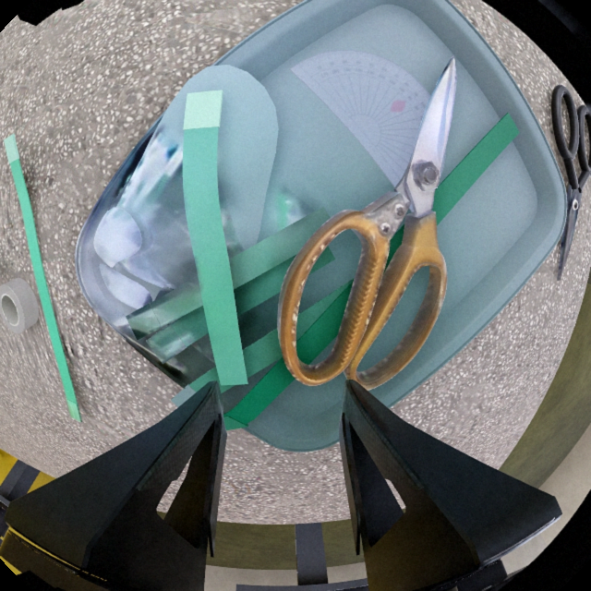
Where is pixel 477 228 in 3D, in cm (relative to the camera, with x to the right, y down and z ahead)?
(11.4, -4.2, 14.0)

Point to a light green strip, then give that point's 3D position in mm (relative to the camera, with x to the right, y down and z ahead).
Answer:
(17, 168), at (-185, -84, 98)

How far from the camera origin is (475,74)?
0.101 meters

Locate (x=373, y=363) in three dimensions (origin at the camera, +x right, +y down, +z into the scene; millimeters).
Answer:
(51, 44, 169)

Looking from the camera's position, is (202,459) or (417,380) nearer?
(202,459)

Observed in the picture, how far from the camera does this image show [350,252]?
0.469 ft

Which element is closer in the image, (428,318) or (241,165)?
(241,165)

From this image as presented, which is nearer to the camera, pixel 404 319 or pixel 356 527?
pixel 356 527

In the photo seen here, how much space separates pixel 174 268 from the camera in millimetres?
133

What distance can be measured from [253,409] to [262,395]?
1.2 centimetres

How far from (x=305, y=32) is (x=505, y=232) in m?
0.170

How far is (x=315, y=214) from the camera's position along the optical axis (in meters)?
0.134

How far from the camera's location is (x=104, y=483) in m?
0.033

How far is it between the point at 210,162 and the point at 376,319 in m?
0.109

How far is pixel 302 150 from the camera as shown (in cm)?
12.3

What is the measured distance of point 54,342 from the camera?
0.154 m

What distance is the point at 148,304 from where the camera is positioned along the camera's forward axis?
5.28 inches

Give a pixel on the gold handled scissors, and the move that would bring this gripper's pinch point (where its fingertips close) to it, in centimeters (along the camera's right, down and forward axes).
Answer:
(422, 242), offset (6.9, -6.4, 2.9)

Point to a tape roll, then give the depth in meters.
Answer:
(22, 313), 0.128 meters

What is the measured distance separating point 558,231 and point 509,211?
0.046 metres
